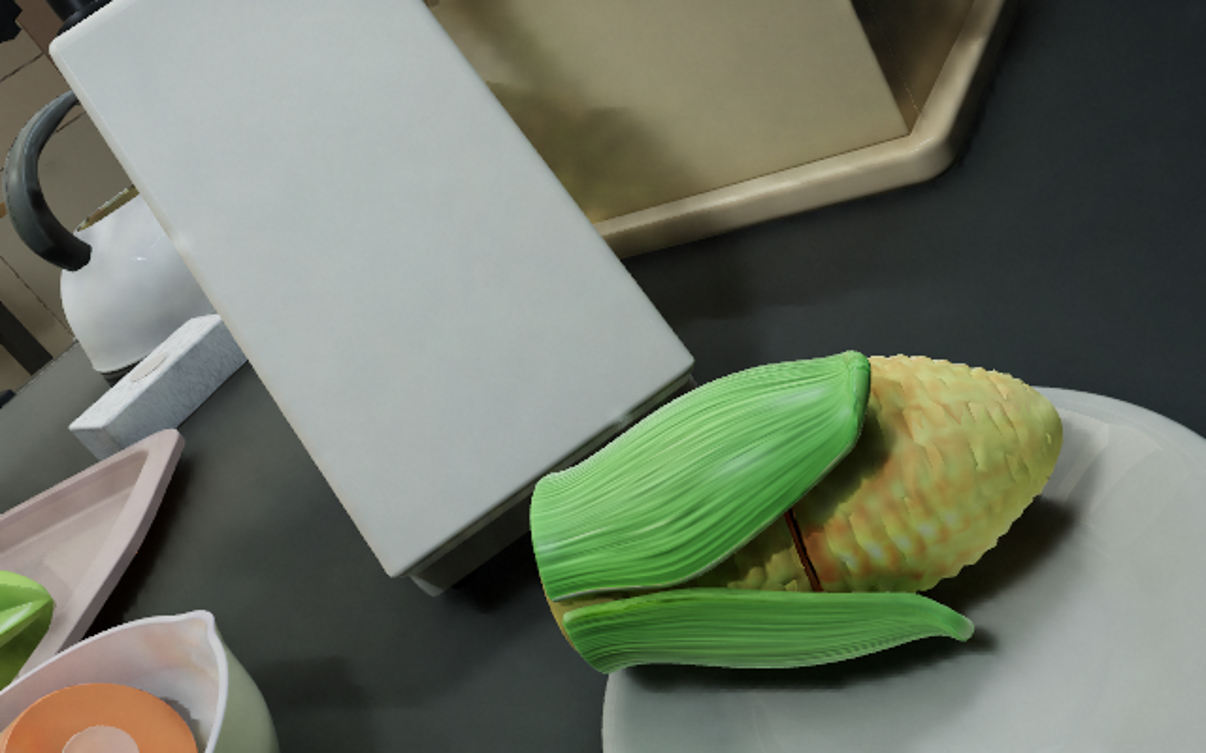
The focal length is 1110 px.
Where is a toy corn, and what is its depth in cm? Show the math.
Position in the image: (786, 627)
Edges: (567, 633), (970, 620)
Size in the image = sqrt((970 - 567)**2 + (633 - 620)**2) = 403 px
True size ~ 5.7 cm
Depth = focal length * true size / size in the image = 1110 * 5.7 / 403 = 15.7 cm
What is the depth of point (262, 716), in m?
0.207
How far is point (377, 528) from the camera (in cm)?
21.7
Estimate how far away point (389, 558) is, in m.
0.217
